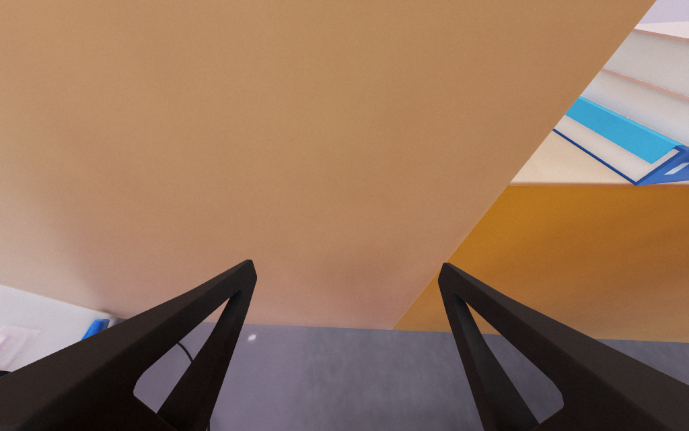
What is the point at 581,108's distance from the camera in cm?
25.0

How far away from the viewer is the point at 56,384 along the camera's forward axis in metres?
0.04

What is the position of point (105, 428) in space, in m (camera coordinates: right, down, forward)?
(-0.053, 0.047, 0.045)

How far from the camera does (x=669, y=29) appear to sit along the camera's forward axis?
0.20 metres

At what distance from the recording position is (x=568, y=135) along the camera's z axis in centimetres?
26.6

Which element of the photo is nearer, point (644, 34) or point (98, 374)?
point (98, 374)

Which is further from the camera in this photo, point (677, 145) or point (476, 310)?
point (677, 145)

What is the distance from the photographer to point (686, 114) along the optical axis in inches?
7.16

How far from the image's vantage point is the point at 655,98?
0.651ft

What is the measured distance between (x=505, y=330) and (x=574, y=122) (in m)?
0.35

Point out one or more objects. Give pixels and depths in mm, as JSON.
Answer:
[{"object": "blue book", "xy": [588, 130], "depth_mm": 246}]

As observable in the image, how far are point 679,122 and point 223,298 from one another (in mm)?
391

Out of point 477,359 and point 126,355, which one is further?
point 477,359

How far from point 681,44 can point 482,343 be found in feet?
1.09

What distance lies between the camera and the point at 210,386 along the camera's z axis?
0.08 m

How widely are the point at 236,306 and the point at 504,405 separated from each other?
0.11 m

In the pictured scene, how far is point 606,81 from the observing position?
0.758 feet

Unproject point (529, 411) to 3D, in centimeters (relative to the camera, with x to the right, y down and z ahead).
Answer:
(6.5, 6.9, 7.2)
